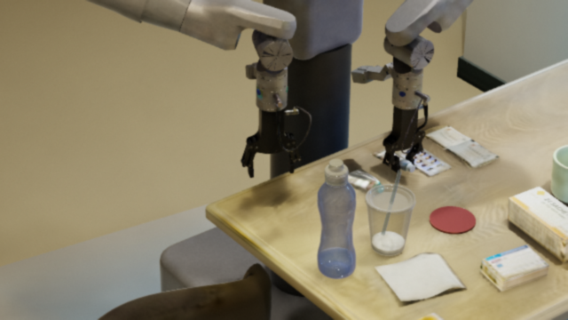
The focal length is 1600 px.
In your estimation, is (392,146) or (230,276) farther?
(230,276)

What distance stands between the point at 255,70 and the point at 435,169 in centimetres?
46.1

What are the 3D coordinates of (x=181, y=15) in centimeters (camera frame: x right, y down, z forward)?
(-18.1, -25.4, 281.7)

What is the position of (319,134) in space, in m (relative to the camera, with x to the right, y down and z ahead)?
(0.073, -0.053, 3.350)

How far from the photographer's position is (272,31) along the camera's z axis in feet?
9.216

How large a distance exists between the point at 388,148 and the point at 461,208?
18.2 centimetres

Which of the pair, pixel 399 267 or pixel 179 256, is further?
pixel 179 256

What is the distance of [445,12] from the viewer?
299.6 centimetres

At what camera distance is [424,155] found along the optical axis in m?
3.245

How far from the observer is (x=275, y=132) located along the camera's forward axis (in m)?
2.942

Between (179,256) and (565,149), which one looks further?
(179,256)

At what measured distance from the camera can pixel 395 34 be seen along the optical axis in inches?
116.62

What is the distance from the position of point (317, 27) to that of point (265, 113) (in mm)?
354

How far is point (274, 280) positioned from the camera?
3603 millimetres

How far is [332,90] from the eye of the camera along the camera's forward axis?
3304 millimetres

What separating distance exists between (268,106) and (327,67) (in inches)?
15.90

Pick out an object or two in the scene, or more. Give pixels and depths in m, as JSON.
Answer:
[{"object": "red coaster", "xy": [454, 226], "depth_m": 3.027}, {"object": "translucent blue water bottle", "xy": [330, 201], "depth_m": 2.791}, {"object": "clear plastic cup", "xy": [382, 229], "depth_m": 2.912}, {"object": "white napkin", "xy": [404, 276], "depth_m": 2.888}]

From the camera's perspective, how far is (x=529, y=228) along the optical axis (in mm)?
2999
